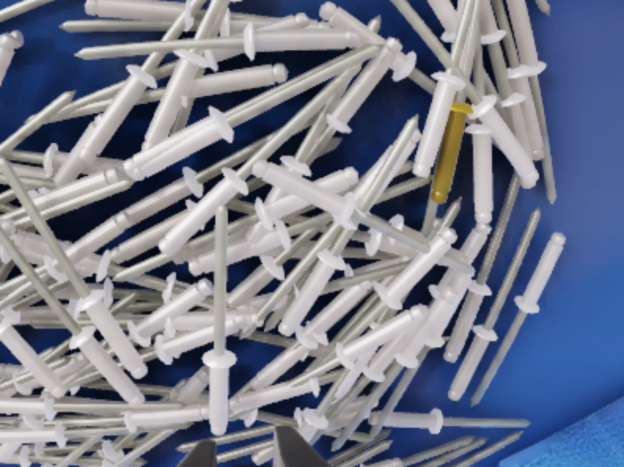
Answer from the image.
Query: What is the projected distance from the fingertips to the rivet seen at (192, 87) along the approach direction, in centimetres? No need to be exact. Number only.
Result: 1
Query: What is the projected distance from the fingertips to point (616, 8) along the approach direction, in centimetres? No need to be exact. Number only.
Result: 2
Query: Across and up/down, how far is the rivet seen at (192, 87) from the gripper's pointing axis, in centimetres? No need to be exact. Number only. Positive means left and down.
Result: (1, -6)
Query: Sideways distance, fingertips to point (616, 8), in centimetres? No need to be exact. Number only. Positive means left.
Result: -7
